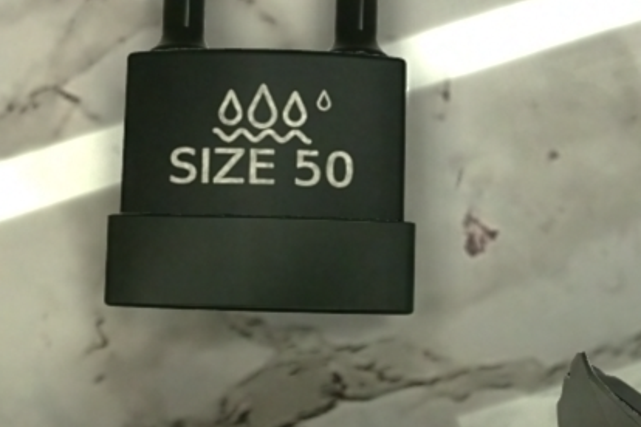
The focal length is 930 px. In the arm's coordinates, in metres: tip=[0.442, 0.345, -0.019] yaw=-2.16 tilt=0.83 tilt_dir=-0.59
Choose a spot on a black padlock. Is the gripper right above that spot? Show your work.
Black padlock: pixel (237, 225)
Going straight down, the gripper lands at: (277, 309)
Offset right in the image ~ -0.006 m
Offset up in the image ~ 0.018 m
Image right, in the arm's axes = (cos(yaw), sin(yaw)) = (cos(-2.16), sin(-2.16)) = (-0.556, -0.831)
Image up, in the arm's axes = (-sin(yaw), cos(yaw)) = (0.831, -0.556)
Move = offset right * image right + offset up * image up = -0.006 * (-0.556, -0.831) + 0.018 * (0.831, -0.556) = (0.018, -0.005) m
New position = tip + move = (0.442, 0.345) + (0.018, -0.005) = (0.460, 0.340) m
Distance to move = sqrt(0.018**2 + (-0.005)**2) = 0.019 m
Lined up (within 0.02 m)? 0.019 < 0.02, so yes
